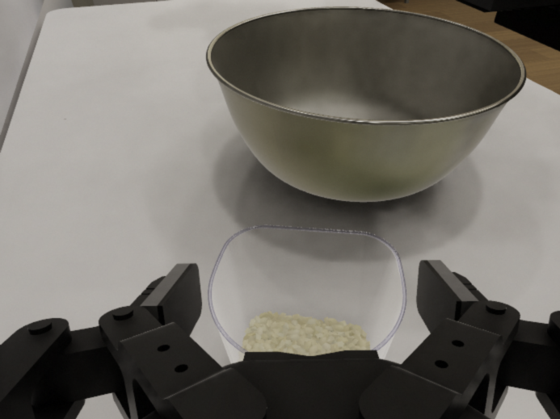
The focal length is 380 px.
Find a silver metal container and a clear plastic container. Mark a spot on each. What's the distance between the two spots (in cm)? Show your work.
Silver metal container: pixel (353, 71), depth: about 37.3 cm
Clear plastic container: pixel (259, 266), depth: about 17.0 cm
Offset across the image: about 18.5 cm
Depth offset = 37.3 - 17.0 = 20.3 cm
Straight-line distance = sqrt(offset across the image^2 + depth offset^2) = sqrt(18.5^2 + 20.3^2) = 27.5 cm
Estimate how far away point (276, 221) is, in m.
0.27
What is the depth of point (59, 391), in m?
0.10
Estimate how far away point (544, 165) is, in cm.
33.3
